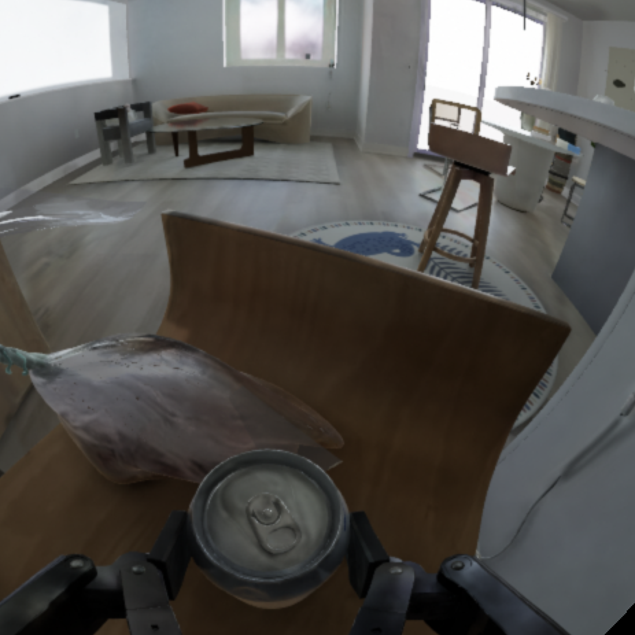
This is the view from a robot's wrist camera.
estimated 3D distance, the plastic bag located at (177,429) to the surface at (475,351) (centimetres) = 20.4
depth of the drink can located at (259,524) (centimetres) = 9.9
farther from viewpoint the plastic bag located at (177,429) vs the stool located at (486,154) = stool
